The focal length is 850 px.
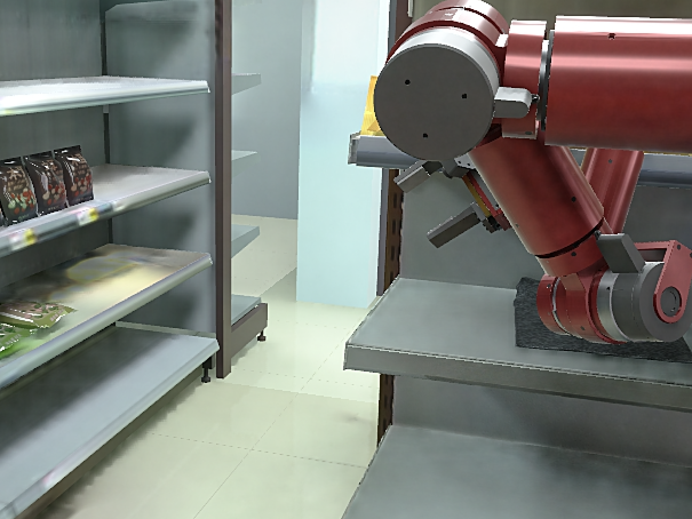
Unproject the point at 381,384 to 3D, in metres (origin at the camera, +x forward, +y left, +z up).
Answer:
(1.665, -0.069, -0.245)

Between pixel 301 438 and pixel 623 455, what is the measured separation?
1298mm

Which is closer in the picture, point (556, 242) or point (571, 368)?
point (556, 242)

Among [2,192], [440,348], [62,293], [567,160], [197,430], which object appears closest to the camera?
[567,160]

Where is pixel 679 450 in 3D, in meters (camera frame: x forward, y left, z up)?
(1.549, -0.607, -0.348)

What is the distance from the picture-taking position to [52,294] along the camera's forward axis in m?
2.44

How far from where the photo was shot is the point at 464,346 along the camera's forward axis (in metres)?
1.25

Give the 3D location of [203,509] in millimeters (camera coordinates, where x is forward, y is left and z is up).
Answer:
(2256, 379, -663)

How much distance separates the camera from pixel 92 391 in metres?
2.54

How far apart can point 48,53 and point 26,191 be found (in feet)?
2.51

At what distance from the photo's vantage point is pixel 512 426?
63.76 inches

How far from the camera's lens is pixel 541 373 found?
3.842ft

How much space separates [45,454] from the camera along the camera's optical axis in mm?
2155

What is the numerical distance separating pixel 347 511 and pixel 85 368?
1596mm

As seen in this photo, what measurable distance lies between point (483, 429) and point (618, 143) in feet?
3.39

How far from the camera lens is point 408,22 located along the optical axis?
4.901ft

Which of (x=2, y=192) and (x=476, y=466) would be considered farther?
(x=2, y=192)

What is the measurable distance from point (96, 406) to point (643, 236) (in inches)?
64.29

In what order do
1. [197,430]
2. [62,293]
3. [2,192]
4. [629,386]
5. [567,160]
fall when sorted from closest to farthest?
1. [567,160]
2. [629,386]
3. [2,192]
4. [62,293]
5. [197,430]

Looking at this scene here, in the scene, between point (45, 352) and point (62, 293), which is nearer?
point (45, 352)

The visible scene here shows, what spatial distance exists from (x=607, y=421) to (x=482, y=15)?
3.365 ft

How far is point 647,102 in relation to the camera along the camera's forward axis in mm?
656

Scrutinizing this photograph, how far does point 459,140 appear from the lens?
684mm
